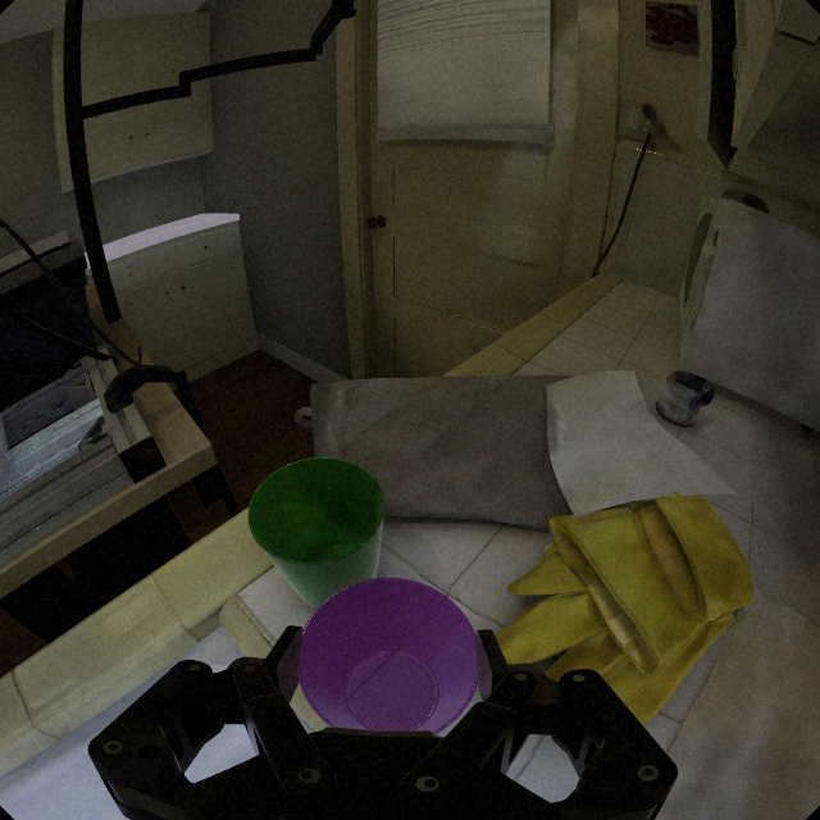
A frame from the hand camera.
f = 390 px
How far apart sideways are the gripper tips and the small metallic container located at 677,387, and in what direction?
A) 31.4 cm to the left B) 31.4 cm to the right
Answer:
B) 31.4 cm to the right
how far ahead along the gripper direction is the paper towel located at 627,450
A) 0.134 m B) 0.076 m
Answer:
A) 0.134 m
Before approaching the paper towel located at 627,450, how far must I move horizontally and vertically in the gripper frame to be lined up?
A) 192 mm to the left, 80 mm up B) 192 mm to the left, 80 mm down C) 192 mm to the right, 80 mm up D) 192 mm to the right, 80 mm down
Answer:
C) 192 mm to the right, 80 mm up
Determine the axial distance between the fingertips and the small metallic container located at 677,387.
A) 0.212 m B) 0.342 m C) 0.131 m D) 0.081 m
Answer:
A) 0.212 m
